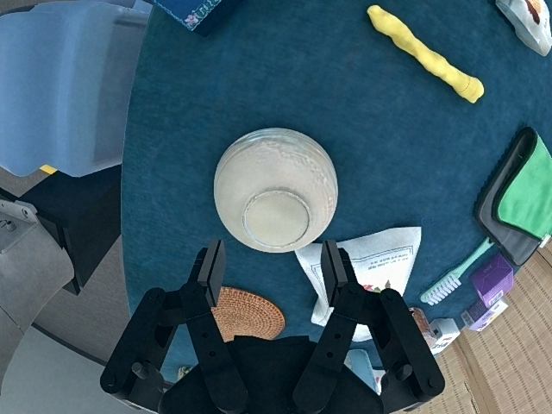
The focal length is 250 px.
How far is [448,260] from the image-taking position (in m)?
0.290

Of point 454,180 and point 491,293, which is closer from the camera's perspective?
point 454,180

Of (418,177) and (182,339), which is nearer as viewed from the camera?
(418,177)

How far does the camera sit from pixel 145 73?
6.81 inches

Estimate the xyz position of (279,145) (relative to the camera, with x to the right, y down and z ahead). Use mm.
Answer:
(3, -46, 179)

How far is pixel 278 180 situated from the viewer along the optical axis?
17.2 centimetres

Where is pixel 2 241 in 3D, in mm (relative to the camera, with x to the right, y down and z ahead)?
(-381, 49, 184)

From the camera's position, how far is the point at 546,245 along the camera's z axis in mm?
516

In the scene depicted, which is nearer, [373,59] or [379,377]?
[373,59]

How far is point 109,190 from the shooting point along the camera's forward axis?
0.371 m

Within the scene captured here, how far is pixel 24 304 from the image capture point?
0.183 m

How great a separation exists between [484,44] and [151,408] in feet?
1.195

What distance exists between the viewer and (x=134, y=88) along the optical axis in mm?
179

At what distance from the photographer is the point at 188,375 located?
7.4 centimetres

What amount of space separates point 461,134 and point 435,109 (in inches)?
1.78

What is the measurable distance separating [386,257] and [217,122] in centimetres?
21.9

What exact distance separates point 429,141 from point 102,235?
1.719 feet
